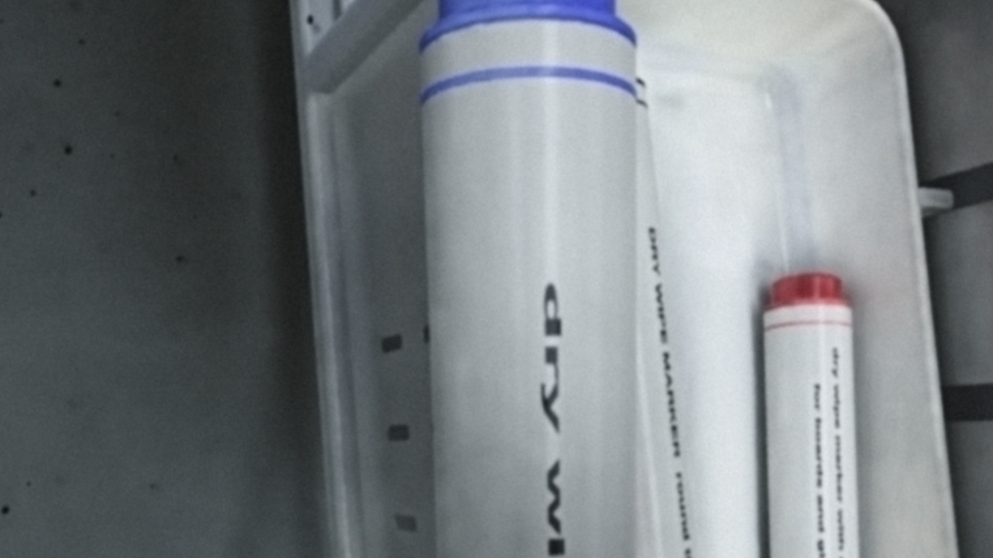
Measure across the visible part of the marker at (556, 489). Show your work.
Actual span ≈ 1.5 cm
Edges: (436, 492), (636, 488)
Apparent span = √((636 - 436)² + (492 - 488)²) = 200 px
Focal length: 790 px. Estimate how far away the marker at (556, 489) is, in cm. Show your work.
Depth = focal length × actual span / apparent span = 790 × 1.5 / 200 = 5.9 cm
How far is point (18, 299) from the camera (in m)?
0.646
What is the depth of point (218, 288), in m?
0.735
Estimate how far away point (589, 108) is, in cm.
5.4
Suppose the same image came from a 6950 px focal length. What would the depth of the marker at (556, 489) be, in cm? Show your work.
Depth = focal length × actual span / apparent span = 6950 × 1.5 / 200 = 52.1 cm
